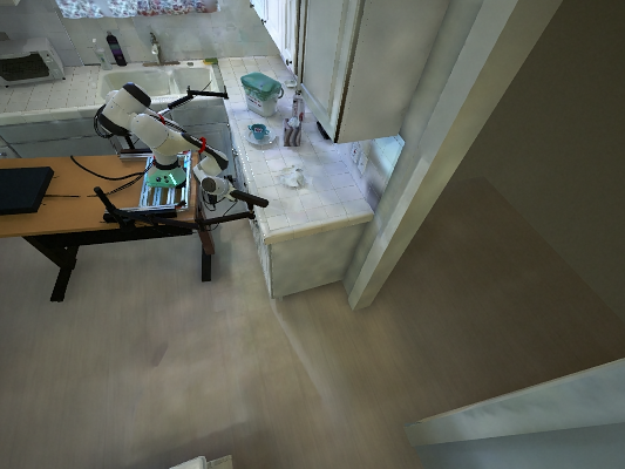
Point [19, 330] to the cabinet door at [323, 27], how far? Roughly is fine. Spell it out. nine feet
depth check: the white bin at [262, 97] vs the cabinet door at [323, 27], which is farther the white bin
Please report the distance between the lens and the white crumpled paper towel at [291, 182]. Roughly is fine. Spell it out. five feet
